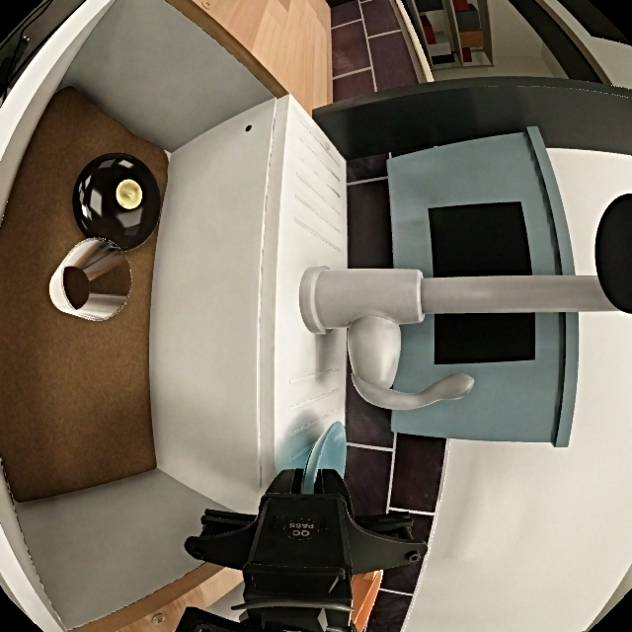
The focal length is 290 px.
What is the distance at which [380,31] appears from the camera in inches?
9.16

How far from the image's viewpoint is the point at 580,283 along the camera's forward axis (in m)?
0.12

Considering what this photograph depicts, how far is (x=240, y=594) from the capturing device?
0.11 m

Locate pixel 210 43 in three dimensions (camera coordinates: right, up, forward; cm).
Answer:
(-7.0, 18.0, 12.0)

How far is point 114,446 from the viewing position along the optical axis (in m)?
0.18

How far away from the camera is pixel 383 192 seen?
0.842 feet

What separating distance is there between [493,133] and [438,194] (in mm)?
100

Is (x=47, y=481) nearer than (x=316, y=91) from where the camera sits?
Yes

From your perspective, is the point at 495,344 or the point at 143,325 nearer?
the point at 495,344

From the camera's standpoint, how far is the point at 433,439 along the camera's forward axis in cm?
22.0

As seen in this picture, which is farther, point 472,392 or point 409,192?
point 409,192

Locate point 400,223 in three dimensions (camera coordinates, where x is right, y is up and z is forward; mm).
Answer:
(67, 74, 214)

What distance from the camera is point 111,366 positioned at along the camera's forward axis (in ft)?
0.61

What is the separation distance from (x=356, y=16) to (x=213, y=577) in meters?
0.60

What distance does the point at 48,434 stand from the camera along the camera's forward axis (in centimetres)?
13.0

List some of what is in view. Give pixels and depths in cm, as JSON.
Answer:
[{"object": "tap spout", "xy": [614, 277], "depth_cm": 5.8}, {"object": "glossy black disc", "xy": [116, 181], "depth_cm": 17.0}, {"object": "tap lever", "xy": [365, 355], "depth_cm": 16.9}, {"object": "clear cup", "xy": [89, 277], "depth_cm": 16.6}]

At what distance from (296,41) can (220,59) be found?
108mm

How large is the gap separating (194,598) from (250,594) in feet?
0.34
